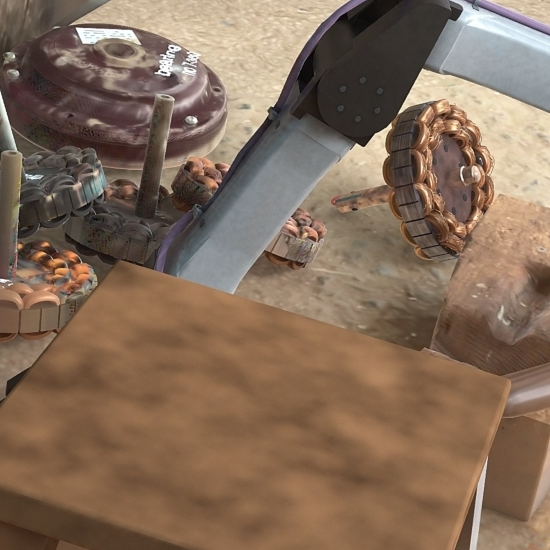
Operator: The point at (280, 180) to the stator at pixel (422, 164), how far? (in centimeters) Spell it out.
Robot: Fifty centimetres.
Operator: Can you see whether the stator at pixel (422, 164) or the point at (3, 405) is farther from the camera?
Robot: The stator at pixel (422, 164).
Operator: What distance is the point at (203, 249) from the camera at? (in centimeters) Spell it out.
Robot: One hundred sixty-six centimetres.
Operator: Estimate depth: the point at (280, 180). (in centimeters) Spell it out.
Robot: One hundred sixty-three centimetres.
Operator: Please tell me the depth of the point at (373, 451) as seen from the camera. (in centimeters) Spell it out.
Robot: One hundred twenty-eight centimetres.
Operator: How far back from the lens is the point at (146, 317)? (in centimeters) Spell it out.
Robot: One hundred thirty-seven centimetres.
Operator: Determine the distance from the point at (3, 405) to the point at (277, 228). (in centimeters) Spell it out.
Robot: Forty-five centimetres.
